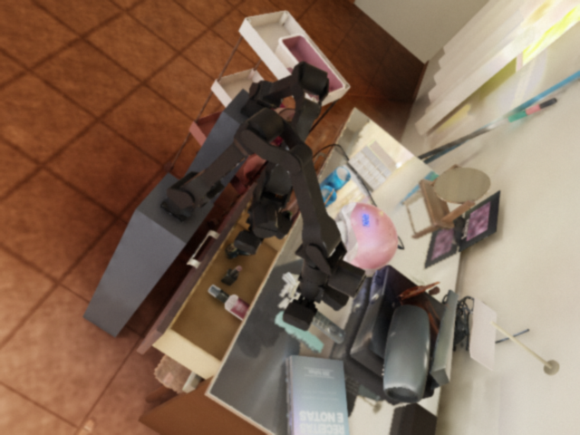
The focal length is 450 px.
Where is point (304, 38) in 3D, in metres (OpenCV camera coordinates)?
(0.049, -0.620, 1.543)

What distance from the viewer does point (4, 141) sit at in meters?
1.80

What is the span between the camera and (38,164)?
1825 millimetres

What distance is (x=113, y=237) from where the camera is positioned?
6.030 feet

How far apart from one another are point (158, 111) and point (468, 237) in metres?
1.60

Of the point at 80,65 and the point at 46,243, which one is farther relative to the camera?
the point at 80,65

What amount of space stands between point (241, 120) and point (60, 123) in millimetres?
1079

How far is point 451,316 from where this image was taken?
3.799ft

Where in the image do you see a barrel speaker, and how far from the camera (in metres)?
[412, 320], 1.054 metres

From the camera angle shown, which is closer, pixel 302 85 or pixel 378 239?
pixel 302 85

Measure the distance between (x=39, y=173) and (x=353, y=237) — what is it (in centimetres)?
132.5

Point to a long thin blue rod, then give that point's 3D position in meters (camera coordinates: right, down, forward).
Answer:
[534, 101], at (0.971, -0.463, 1.770)

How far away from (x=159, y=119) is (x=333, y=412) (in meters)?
1.73

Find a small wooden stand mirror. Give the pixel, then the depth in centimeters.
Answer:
[458, 183], 153.7 centimeters

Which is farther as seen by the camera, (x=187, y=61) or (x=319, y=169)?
(x=187, y=61)

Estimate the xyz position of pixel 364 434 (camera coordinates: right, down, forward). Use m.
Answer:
(0.175, 0.508, 1.043)

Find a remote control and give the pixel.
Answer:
(322,325)

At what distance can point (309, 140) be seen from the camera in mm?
2753

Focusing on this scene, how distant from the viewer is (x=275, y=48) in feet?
5.01

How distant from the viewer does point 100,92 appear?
7.033 feet

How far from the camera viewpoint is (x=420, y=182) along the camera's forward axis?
1.65 metres

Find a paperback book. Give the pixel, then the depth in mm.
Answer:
(309, 393), 1006 mm
